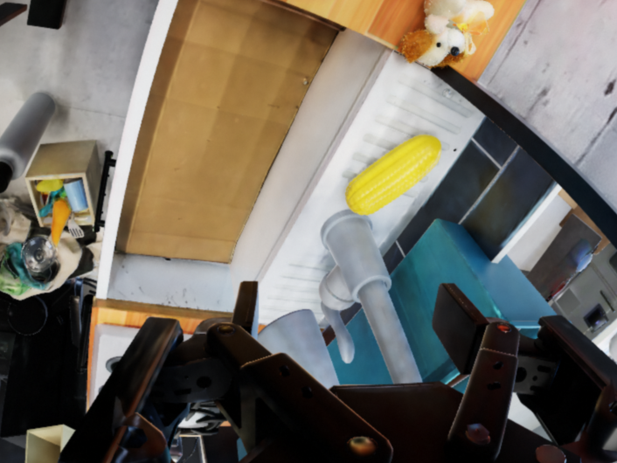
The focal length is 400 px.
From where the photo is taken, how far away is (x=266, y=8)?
0.988 ft

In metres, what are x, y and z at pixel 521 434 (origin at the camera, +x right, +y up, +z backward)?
(0.051, -0.046, -0.076)

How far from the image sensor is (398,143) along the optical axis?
0.320 m

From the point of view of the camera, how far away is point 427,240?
0.320 m

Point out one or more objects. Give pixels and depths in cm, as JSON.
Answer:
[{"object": "yellow corn", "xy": [380, 180], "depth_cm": 31.0}, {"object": "small plush dog", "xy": [459, 18], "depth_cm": 22.4}]

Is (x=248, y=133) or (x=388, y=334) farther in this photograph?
(x=248, y=133)

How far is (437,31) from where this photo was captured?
8.88 inches

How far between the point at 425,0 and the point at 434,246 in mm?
186

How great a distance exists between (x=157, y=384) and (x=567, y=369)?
130 mm

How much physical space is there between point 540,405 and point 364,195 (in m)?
0.226

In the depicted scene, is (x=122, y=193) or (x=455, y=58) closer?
(x=455, y=58)

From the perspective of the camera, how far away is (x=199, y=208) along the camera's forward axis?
429 millimetres

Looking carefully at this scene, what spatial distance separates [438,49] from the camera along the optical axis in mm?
239

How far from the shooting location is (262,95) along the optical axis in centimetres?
36.3

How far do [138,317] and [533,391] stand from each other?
0.377m

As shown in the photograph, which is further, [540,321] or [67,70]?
[67,70]

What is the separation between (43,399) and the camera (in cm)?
81.6

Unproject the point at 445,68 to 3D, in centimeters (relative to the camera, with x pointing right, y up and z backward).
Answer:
(10.2, 11.8, -26.4)
